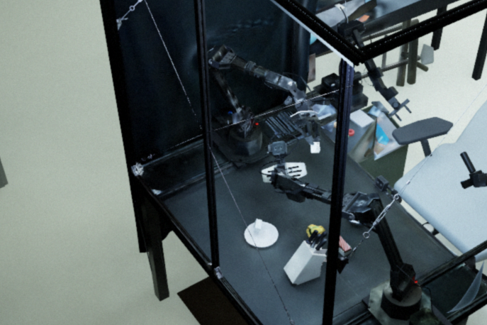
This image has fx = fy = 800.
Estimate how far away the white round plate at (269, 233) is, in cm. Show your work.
Actual size ≈ 12.2 cm
Edge pixels: (244, 234), (278, 234)
Size in the image = 278 - 244 = 34 px
Distance from the camera = focal length * actual size / size in the image = 800 * 12.2 / 34 = 287.1 cm
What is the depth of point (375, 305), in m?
2.643
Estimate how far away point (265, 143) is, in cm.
318.4
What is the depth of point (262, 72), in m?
2.868
